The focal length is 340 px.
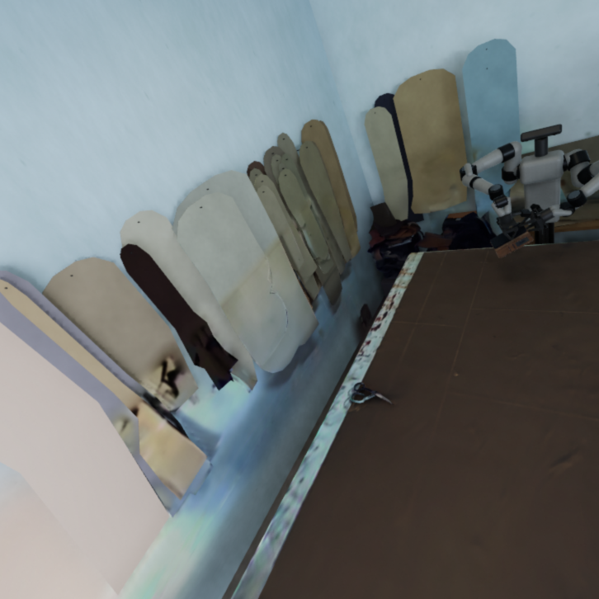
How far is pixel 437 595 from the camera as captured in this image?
3.211 feet

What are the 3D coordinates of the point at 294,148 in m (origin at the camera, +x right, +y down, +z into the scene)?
(-0.033, -1.058, 2.383)

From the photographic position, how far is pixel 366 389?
5.381 ft

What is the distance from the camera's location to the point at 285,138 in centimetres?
231.5

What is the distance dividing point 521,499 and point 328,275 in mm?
1924

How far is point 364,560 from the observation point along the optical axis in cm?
112.1

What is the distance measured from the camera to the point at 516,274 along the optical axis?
1.842 m

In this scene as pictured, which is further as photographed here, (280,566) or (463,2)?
(463,2)

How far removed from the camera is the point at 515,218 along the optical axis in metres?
2.536

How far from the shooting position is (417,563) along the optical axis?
1056mm

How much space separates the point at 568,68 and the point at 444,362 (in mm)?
2047

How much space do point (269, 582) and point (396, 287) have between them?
165.9 centimetres

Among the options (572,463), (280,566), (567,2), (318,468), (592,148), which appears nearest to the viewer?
(572,463)

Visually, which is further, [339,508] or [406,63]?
[406,63]

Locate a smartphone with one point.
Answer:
[506,247]

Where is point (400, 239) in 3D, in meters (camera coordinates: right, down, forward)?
(0.958, -0.567, 3.170)

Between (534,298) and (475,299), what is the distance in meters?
0.265

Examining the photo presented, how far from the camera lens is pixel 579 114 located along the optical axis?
219.3 cm
